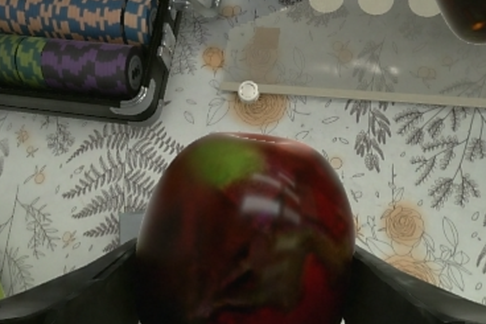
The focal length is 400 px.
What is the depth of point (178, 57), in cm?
33.6
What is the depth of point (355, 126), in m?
0.304
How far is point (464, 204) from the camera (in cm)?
28.1
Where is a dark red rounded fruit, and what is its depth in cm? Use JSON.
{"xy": [225, 299], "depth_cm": 10.8}
